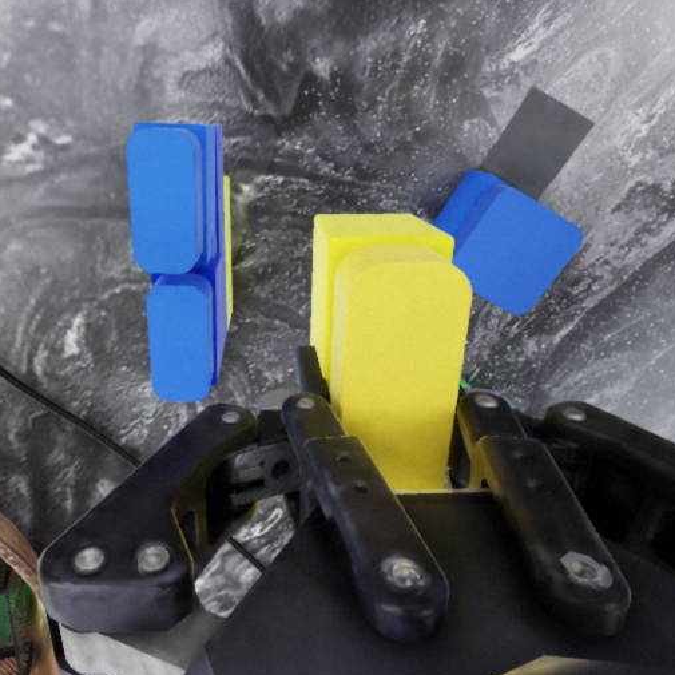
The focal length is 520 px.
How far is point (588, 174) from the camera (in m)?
0.341
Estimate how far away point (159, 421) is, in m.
0.418
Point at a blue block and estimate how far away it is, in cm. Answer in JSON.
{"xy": [488, 249], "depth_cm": 30.1}
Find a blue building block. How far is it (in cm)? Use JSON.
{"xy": [161, 225], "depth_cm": 22.3}
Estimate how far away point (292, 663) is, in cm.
6.8
